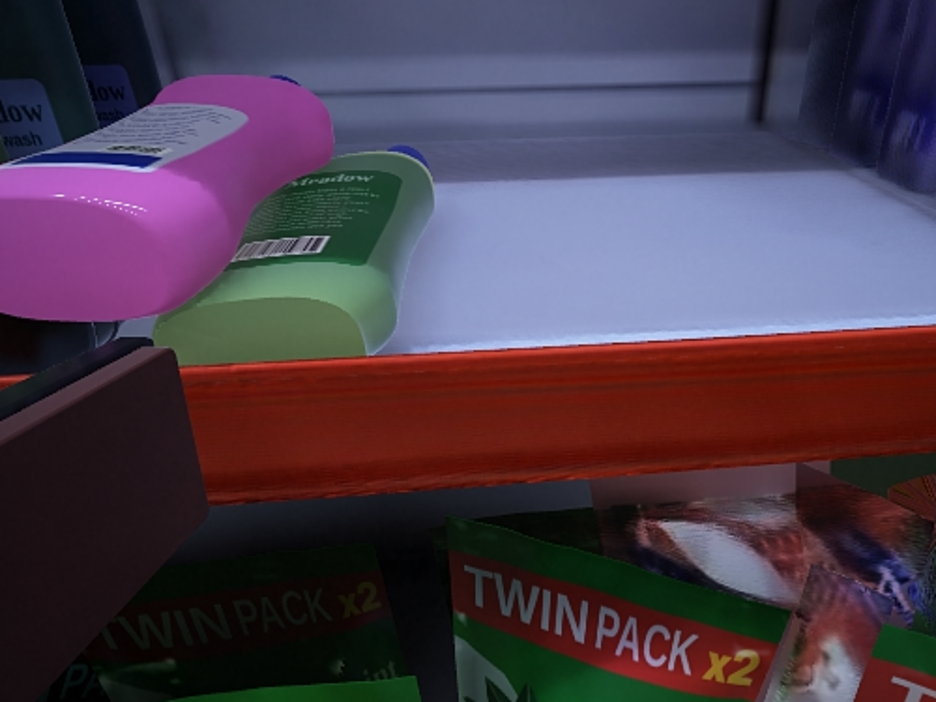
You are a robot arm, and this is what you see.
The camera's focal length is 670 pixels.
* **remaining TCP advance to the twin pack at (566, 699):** 185 mm.
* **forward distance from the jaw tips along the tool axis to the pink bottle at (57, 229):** 124 mm.
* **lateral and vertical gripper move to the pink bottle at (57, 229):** 147 mm to the left and 4 mm up.
